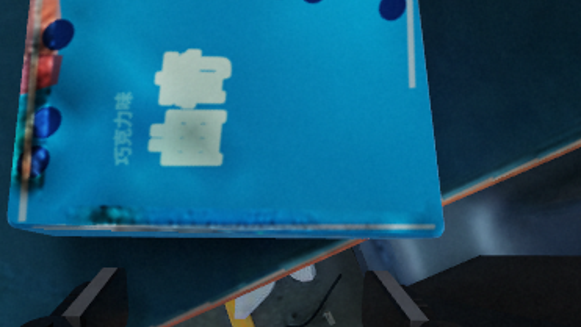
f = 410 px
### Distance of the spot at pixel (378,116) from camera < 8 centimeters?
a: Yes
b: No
b

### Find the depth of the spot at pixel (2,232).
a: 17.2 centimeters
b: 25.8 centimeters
a

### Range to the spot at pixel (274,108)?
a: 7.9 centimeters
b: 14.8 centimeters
b

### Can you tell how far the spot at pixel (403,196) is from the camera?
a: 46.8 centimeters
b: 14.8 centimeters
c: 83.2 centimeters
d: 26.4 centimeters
b

